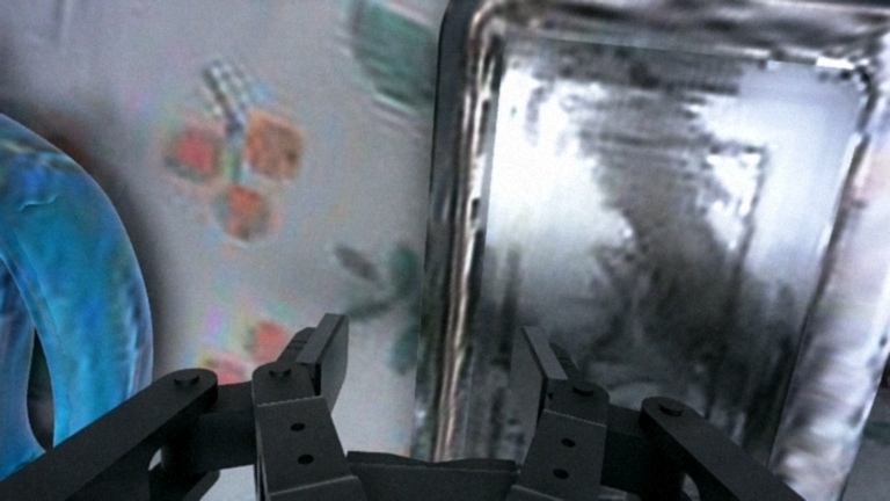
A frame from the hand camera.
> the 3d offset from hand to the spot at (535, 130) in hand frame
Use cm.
Right by 4.0 cm, up by 6.8 cm, forward by 4.8 cm.
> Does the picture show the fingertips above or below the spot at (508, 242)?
Below.
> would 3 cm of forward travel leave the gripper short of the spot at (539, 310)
Yes.
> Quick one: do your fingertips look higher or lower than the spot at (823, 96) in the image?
Lower.
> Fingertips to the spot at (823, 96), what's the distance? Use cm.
17.5 cm.
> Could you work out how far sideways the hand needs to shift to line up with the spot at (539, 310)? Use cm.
Right by 4.5 cm.
